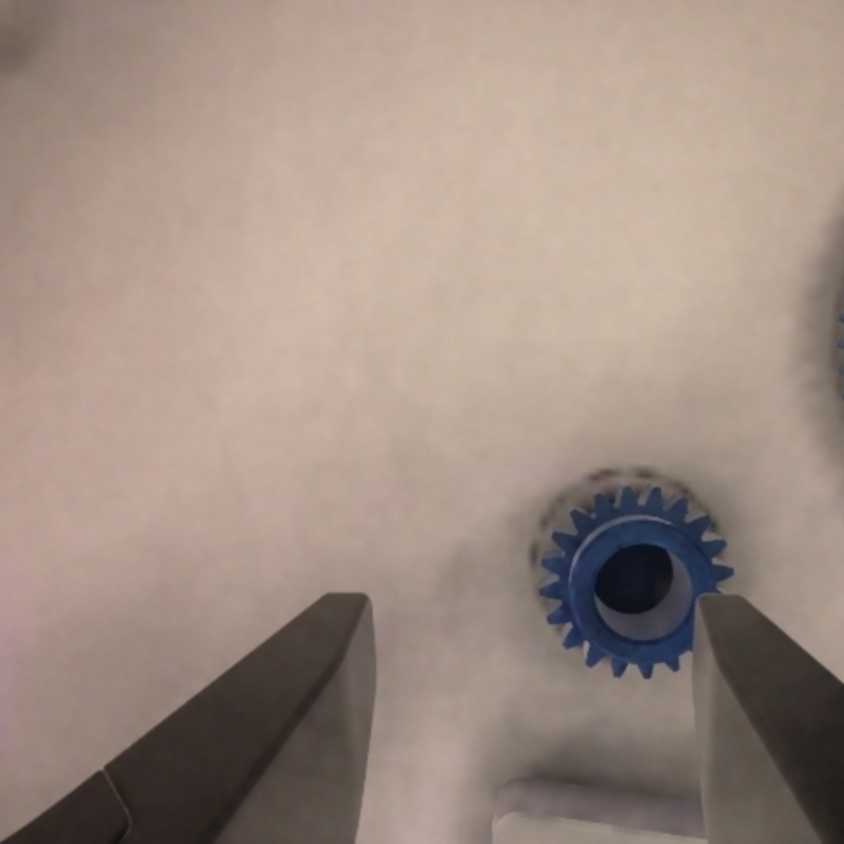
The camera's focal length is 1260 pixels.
**Say how far the tool tip is from the point at (x=97, y=106). No need to be exact.**
3 inches

**Say how far the tool tip is from the point at (x=174, y=81). No need to be exact.**
3 inches

**Say how far the tool tip is from the point at (x=540, y=20). No need to be exact.**
3 inches

